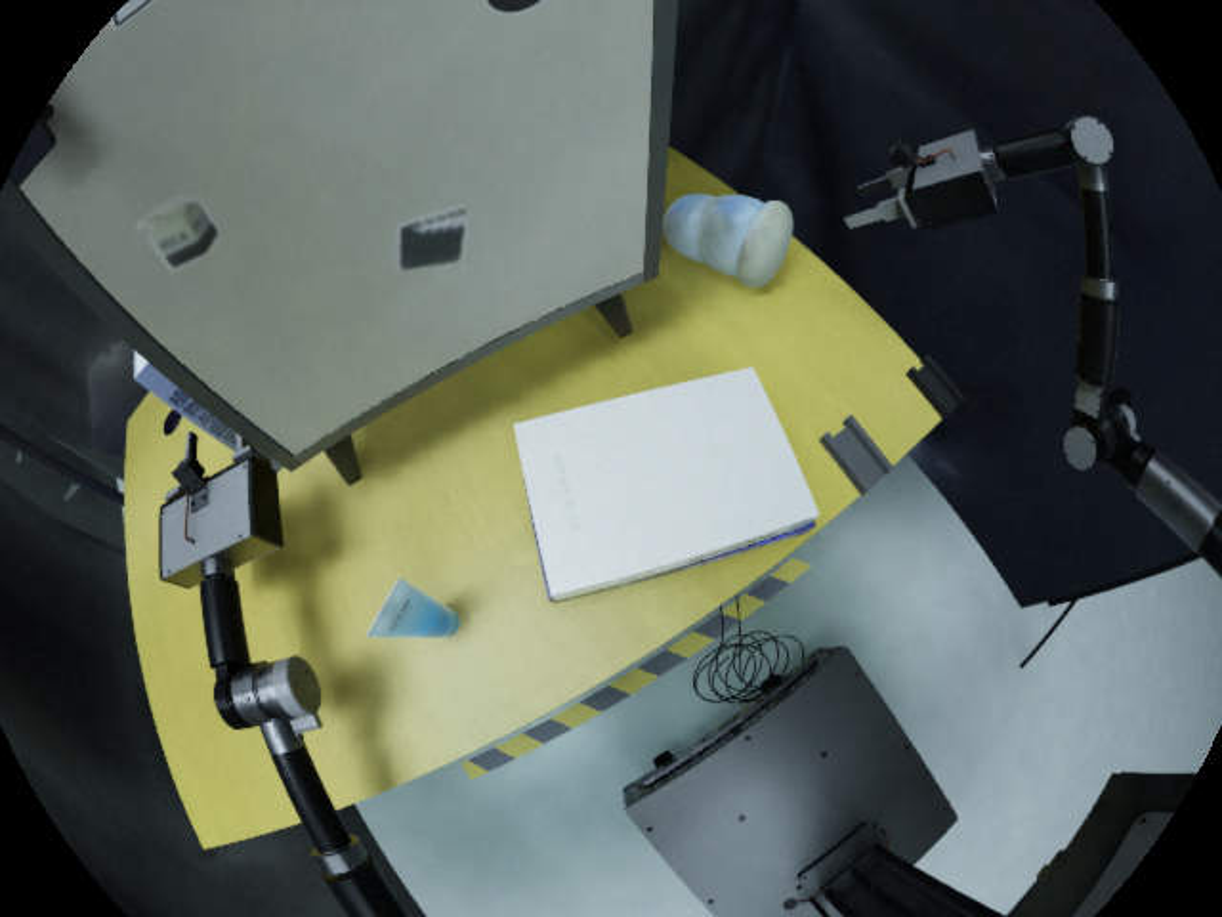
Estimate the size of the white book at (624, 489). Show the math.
Real size ≈ 24.5 cm
Endpoints: (532, 512), (790, 448)
Size in the image = √((790 - 532)² + (512 - 448)²) = 266 px
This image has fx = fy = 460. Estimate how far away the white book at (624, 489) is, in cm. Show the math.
Distance = focal length · real size / size in the image = 460 · 24.5 / 266 = 42.4 cm
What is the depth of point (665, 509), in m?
0.39
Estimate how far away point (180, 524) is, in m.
0.31
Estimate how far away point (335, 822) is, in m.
0.24
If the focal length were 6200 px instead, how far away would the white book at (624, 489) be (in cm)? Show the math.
Distance = focal length · real size / size in the image = 6200 · 24.5 / 266 = 571.1 cm
